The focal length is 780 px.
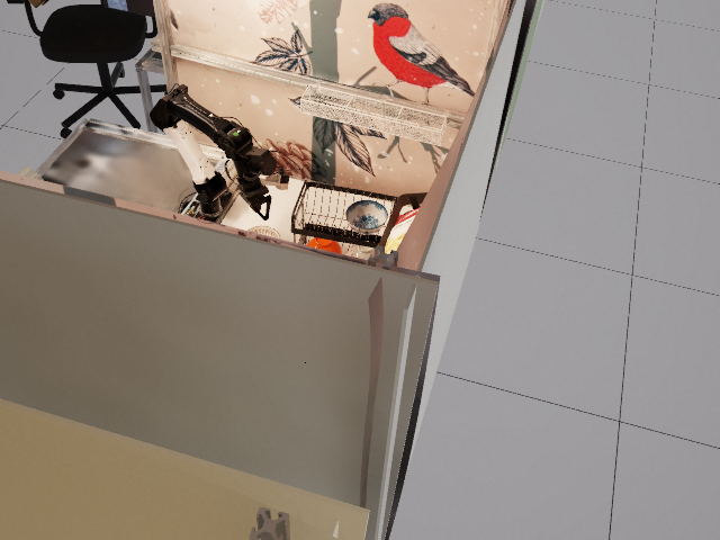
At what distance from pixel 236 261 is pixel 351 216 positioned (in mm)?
1080

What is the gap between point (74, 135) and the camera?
2.765 metres

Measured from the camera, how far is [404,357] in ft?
3.760

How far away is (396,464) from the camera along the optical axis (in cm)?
141.0

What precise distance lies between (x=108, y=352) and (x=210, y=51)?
4.359 ft

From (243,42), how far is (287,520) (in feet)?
6.189

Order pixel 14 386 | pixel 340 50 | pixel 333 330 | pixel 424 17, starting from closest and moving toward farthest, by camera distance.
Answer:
1. pixel 333 330
2. pixel 14 386
3. pixel 424 17
4. pixel 340 50

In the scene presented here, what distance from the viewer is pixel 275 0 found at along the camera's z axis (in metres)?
2.278

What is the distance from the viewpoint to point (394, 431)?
129.6cm

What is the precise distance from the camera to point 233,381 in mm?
1379

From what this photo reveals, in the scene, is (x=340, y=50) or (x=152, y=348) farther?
(x=340, y=50)

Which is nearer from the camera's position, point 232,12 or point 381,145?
point 232,12

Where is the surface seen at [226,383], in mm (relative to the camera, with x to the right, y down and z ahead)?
(-237, 201, 1389)

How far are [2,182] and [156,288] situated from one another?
0.277 m

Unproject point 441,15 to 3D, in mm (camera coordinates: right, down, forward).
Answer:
(224, -700, 2148)

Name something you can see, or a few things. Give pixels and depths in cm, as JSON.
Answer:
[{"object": "black dish rack", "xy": [338, 237], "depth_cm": 211.2}, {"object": "white wire mesh basket", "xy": [356, 124], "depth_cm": 234.9}]

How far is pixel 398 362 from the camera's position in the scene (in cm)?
111.8

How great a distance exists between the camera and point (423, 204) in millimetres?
1197
